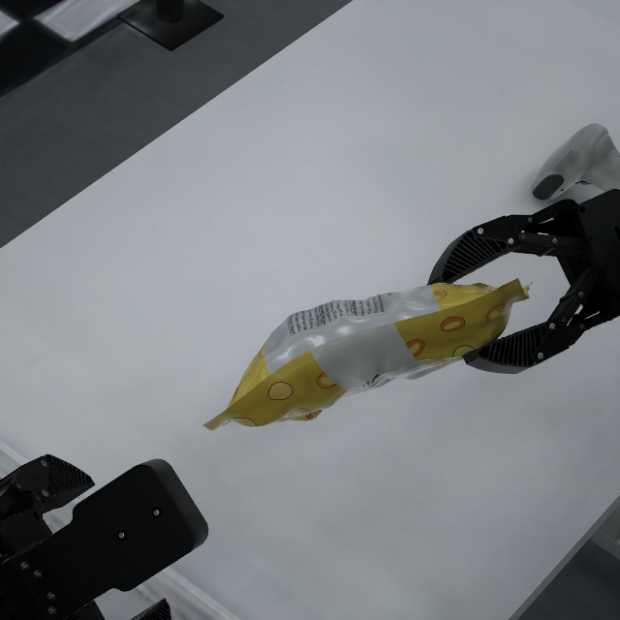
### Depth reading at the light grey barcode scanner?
1.6 metres.

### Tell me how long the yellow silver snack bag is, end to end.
0.2 metres.

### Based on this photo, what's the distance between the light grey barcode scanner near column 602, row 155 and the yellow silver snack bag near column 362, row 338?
0.6 metres.

